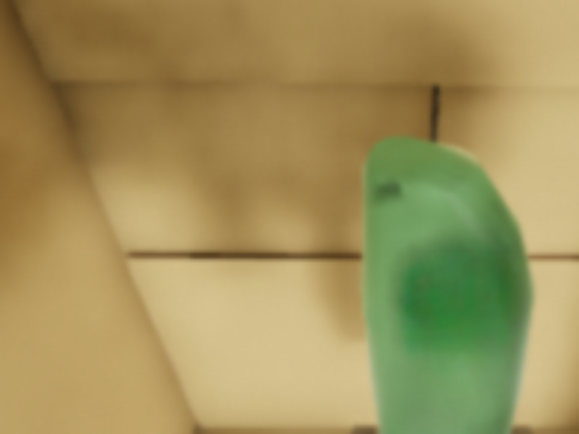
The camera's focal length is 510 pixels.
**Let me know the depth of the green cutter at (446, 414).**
7.0 centimetres.

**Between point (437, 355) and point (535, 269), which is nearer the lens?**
Point (437, 355).

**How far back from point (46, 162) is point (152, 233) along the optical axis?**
3.1 centimetres.

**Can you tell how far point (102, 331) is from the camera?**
20.3 centimetres.

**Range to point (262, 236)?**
19.4 centimetres.

